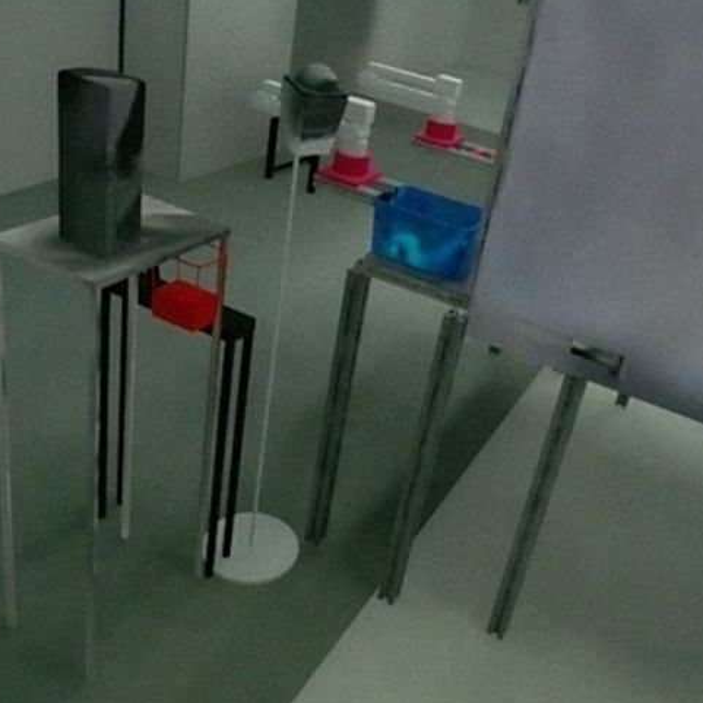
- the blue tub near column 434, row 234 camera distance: 5.1 feet
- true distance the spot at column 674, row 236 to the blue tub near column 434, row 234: 1.5 feet
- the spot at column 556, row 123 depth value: 4.4 feet
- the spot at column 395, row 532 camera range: 5.9 feet
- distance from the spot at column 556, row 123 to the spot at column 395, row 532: 3.0 feet
